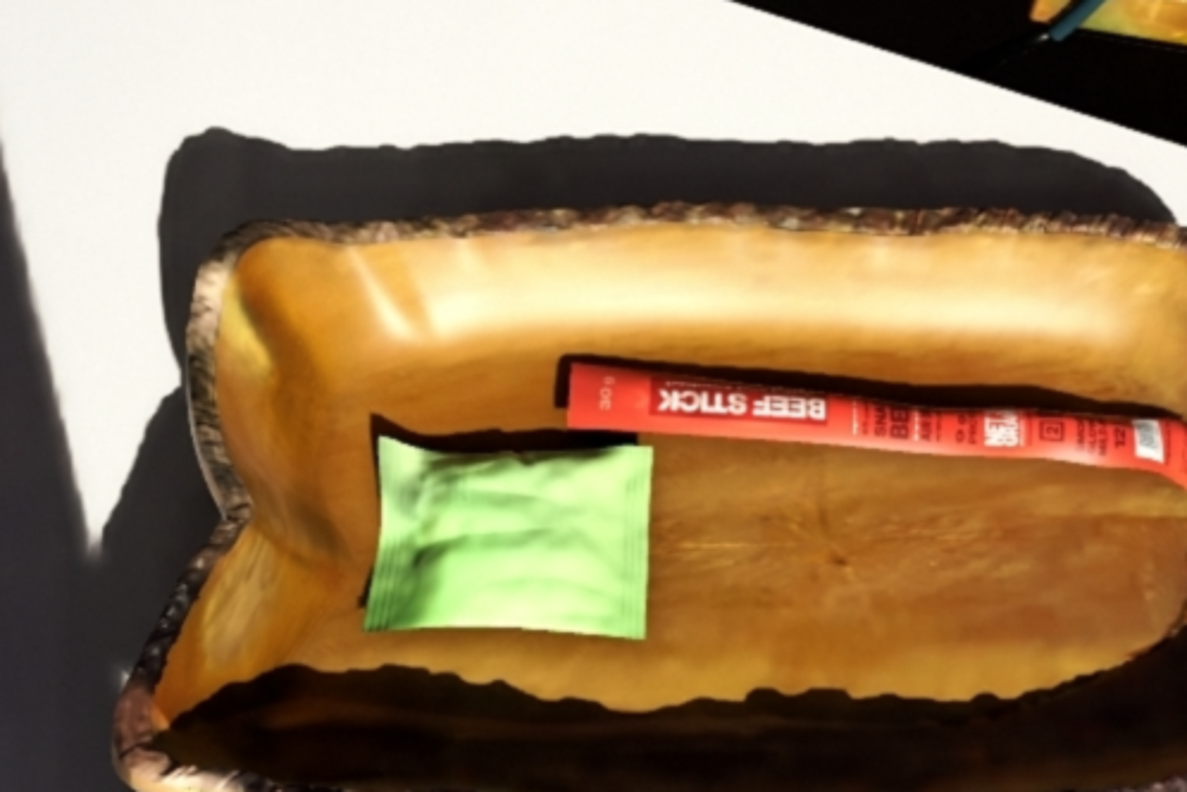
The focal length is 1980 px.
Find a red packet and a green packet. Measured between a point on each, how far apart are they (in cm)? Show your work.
Red packet: pixel (854, 416), depth ≈ 75.8 cm
Green packet: pixel (504, 545), depth ≈ 71.2 cm
Offset across the image ≈ 13.8 cm
Depth offset = 75.8 − 71.2 = 4.6 cm
Distance = √(offset across the image² + depth offset²) = √(13.8² + 4.6²) = 14.5 cm
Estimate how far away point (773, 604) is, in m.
0.73
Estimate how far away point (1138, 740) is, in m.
0.72
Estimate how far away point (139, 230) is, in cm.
81.1
